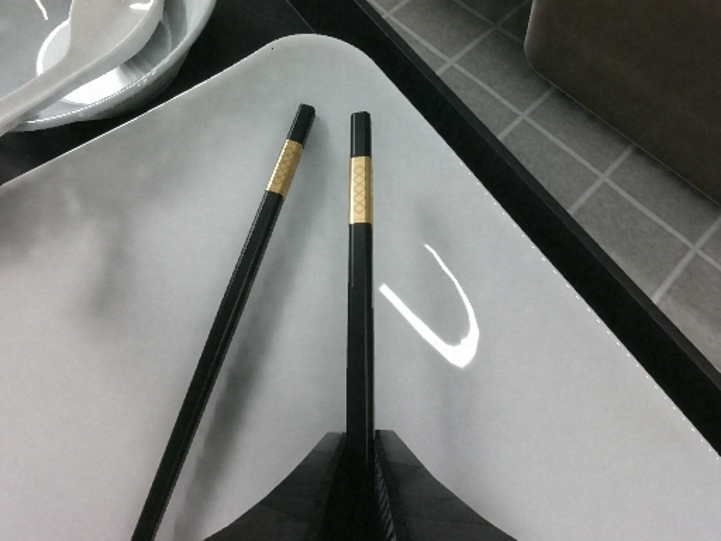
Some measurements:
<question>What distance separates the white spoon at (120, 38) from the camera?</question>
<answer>151 mm.</answer>
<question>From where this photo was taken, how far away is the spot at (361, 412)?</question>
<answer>75 mm.</answer>
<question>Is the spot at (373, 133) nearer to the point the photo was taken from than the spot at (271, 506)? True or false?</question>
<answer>False.</answer>
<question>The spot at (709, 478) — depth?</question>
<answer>83 mm.</answer>
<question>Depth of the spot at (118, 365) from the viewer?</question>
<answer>111 mm.</answer>
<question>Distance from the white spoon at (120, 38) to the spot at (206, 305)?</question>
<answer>143 mm.</answer>
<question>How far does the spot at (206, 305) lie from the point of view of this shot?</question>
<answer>117 mm.</answer>
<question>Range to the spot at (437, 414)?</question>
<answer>106 mm.</answer>
